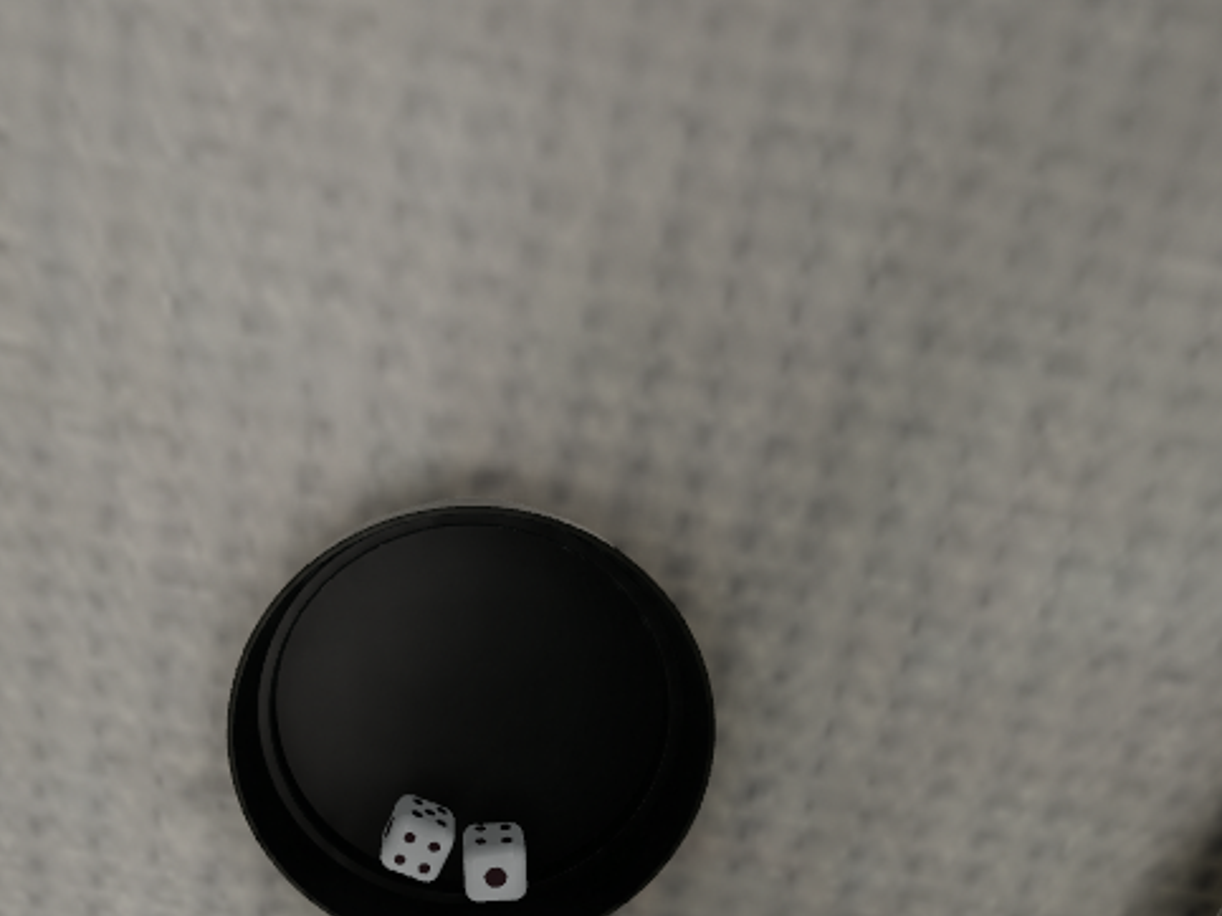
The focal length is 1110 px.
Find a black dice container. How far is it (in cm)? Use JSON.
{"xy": [618, 727], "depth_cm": 20.3}
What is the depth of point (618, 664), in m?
0.199
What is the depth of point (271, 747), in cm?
19.9
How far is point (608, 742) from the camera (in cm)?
20.4
